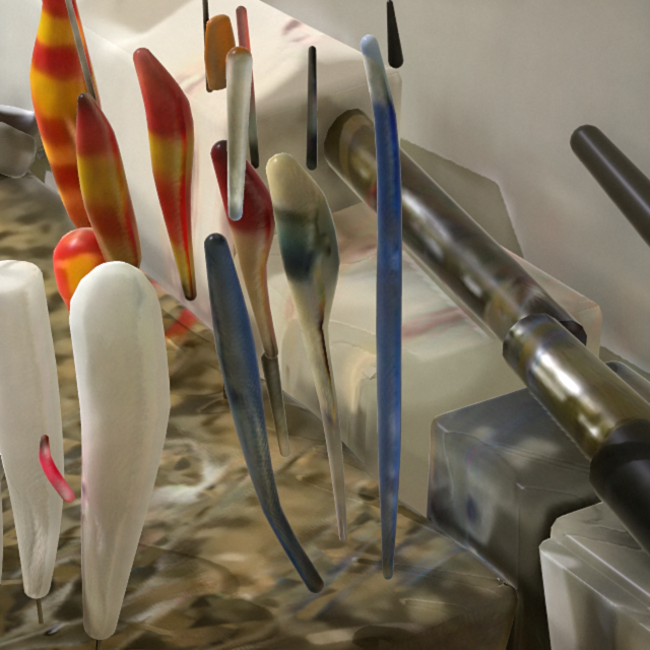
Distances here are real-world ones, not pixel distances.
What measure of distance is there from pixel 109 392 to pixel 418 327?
0.545ft

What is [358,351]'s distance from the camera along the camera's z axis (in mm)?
622

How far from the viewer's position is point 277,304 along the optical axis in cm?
65.4

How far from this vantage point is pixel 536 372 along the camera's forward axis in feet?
1.865

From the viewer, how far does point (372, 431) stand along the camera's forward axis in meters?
0.617

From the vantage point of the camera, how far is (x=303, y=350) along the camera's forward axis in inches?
25.33

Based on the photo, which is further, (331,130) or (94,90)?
(331,130)

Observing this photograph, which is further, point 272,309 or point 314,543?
point 272,309

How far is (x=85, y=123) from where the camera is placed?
0.596 meters

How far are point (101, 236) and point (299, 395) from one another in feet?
0.252

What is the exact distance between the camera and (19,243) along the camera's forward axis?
27.98 inches

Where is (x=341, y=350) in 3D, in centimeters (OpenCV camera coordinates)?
(0.4, 0.7, 62.5)

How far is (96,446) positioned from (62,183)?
0.160 metres

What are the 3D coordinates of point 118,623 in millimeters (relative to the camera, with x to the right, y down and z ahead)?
(-47, 68, 541)

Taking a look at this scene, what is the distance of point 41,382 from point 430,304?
166 mm

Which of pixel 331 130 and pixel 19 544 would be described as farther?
pixel 331 130

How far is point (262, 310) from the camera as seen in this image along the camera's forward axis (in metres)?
0.567
